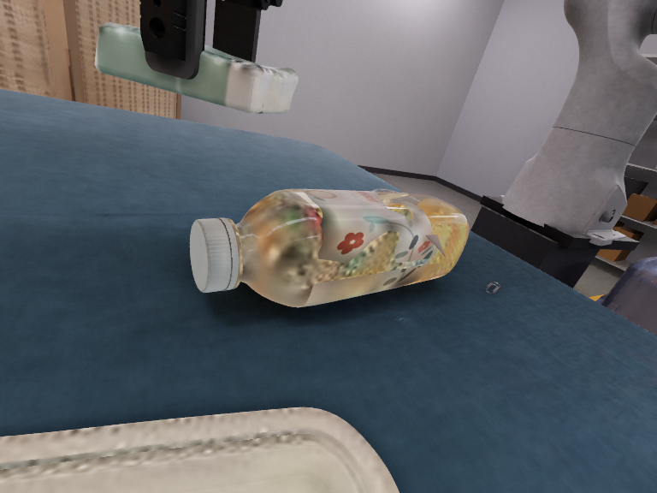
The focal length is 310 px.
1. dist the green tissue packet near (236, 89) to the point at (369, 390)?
They're about 14.2 cm apart.
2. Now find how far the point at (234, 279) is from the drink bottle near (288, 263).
Straight line: 2.6 cm.
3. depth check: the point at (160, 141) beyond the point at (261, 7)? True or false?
true
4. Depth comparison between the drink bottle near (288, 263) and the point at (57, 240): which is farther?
The point at (57, 240) is deeper.
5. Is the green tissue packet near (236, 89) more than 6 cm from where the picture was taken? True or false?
true
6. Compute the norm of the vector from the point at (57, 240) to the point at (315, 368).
17.0 cm or so.
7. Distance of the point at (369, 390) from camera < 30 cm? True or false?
true
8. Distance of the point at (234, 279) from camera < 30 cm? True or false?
true
